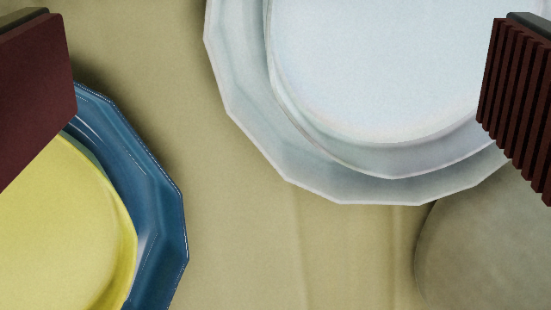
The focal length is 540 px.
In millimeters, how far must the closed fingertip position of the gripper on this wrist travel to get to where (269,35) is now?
35

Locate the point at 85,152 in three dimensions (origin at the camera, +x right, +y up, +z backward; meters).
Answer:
(-0.057, 0.001, -0.160)

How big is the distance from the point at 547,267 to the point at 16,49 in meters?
0.16

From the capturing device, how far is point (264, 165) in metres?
0.20

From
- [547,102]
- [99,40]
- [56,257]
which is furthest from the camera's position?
[56,257]

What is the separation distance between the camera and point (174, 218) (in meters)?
0.18

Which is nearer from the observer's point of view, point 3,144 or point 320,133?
point 3,144

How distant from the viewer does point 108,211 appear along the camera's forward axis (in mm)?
181

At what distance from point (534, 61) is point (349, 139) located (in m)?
0.11

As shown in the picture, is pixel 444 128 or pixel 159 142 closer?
pixel 159 142

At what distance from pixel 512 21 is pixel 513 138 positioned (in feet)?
0.07

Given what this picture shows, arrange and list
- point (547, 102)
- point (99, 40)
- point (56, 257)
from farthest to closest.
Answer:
point (56, 257) > point (99, 40) > point (547, 102)

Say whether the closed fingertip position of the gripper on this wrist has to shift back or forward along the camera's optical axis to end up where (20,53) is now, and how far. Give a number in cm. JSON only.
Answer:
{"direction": "back", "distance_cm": 3.2}

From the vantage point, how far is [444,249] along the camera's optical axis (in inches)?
8.20

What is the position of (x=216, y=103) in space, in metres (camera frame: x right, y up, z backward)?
(-0.020, 0.017, -0.180)

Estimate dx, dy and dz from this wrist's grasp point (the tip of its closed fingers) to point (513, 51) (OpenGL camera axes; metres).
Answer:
(0.042, -0.005, 0.025)

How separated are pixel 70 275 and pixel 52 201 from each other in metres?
0.03

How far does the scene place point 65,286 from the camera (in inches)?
7.44

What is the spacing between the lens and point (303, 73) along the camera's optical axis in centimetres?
17.8

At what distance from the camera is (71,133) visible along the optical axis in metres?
0.17

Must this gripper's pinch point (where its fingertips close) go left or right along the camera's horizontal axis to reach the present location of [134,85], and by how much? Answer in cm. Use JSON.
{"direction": "left", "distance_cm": 4.5}

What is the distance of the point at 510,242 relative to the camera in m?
0.18

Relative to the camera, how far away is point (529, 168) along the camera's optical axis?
0.09 meters

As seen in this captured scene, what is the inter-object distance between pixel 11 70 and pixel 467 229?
0.17 m

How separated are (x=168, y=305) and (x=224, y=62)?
8.6 cm

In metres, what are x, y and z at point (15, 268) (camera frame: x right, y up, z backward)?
(-0.087, -0.038, -0.181)

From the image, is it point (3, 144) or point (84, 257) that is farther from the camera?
point (84, 257)
